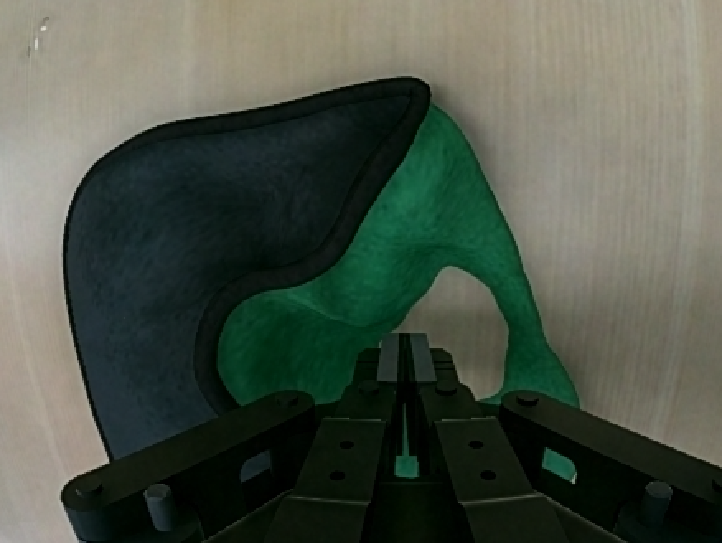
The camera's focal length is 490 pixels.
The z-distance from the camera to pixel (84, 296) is 0.164 m.
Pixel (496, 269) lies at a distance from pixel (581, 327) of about 0.043 m.
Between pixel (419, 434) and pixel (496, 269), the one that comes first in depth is pixel (419, 434).
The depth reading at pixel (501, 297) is 0.168 m.
